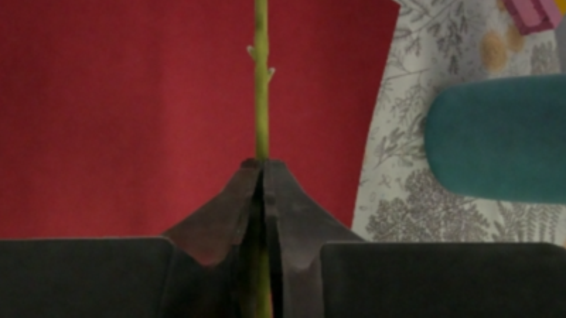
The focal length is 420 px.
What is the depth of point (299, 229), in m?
0.08
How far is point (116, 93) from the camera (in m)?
0.23
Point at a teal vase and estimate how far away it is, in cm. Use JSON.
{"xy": [539, 139], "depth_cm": 26.5}
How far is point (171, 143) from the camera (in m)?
0.24
